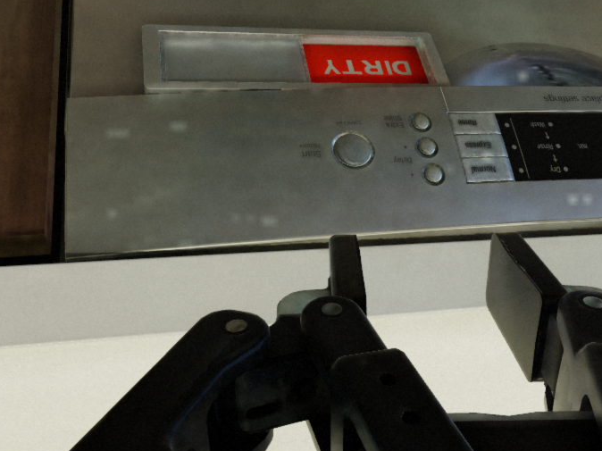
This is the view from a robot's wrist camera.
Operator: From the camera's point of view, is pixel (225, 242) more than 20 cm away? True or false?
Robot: true
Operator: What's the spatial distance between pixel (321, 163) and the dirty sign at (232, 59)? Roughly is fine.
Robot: Straight-line distance, pixel (321, 163) to the dirty sign at (232, 59): 8 cm.
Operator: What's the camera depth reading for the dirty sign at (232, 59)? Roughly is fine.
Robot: The range from the camera to the dirty sign at (232, 59) is 36 cm.
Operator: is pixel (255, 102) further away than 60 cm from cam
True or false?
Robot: false
